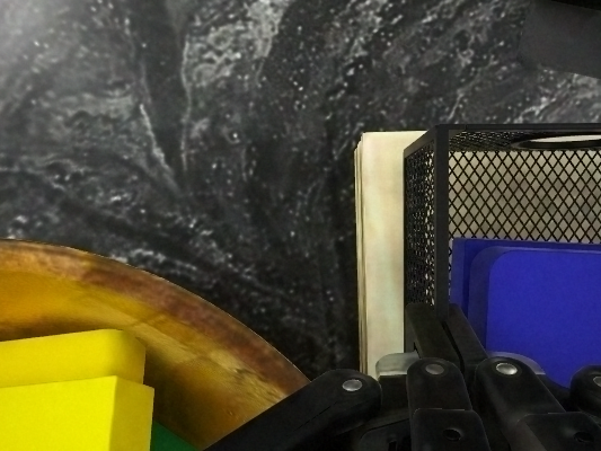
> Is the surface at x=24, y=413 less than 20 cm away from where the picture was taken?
nope
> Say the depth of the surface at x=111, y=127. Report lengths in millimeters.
roughly 302 mm
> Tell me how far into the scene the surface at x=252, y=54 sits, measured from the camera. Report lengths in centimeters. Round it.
roughly 30 cm
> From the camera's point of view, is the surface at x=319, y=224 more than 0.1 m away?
yep
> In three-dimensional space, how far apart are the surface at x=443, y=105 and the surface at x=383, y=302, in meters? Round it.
roughly 0.12 m
